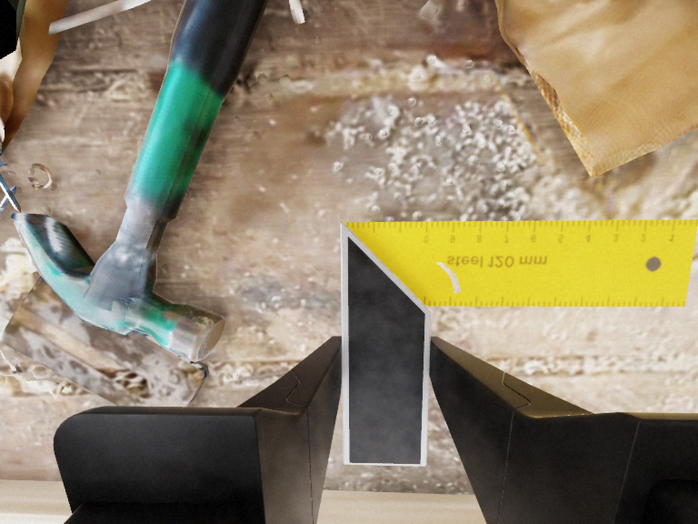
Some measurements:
Query: The hammer at pixel (193, 93) is how far from the camera? Tell me briefly.
Result: About 108 mm.
Query: Report the depth value at the point at (541, 19). Tell me briefly.
Result: That's 105 mm.
Query: How far do you reckon the point at (155, 129) is from the hammer at pixel (193, 93)? Tell me briefly.
Result: approx 22 mm
Query: Give the depth of the point at (14, 59) relative to the camera. Tell me briefly.
Result: Around 105 mm.
Query: How much is the distance from the point at (210, 71) to the point at (447, 241)? Tell me briefly.
Result: I get 119 mm.
Query: Calculate the distance from the point at (145, 136) to the point at (541, 19). Tell me briefly.
Result: Best guess: 172 mm.
